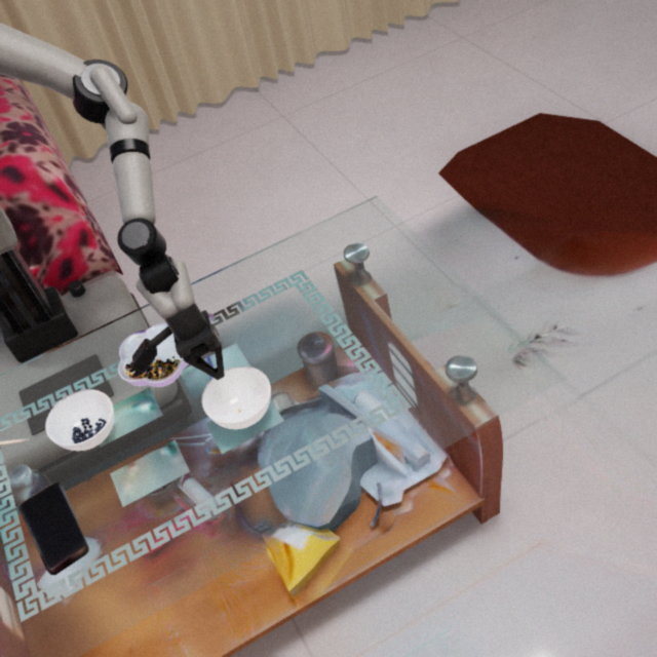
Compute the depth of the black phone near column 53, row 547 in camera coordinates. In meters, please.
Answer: 1.21
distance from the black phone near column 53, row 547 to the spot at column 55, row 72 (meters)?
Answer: 0.77
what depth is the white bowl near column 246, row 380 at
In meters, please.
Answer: 1.36
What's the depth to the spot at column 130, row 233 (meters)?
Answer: 1.20
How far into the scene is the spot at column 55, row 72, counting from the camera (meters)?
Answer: 1.26
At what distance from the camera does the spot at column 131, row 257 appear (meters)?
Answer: 1.21
